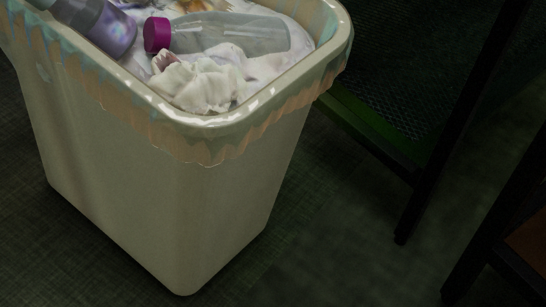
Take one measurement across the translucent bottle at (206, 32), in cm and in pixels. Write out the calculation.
True span ≈ 14.5 cm
Opposite edges: (143, 30), (290, 36)
Apparent span = √((290 - 143)² + (36 - 30)²) = 147 px
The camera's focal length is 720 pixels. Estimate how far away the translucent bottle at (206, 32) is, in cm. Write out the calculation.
Depth = focal length · true span / apparent span = 720 · 14.5 / 147 = 71.0 cm
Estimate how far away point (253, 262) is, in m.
0.922
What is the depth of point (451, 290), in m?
0.894
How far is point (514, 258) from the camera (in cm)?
81.0
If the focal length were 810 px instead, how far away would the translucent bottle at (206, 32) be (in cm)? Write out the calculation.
Depth = focal length · true span / apparent span = 810 · 14.5 / 147 = 79.9 cm
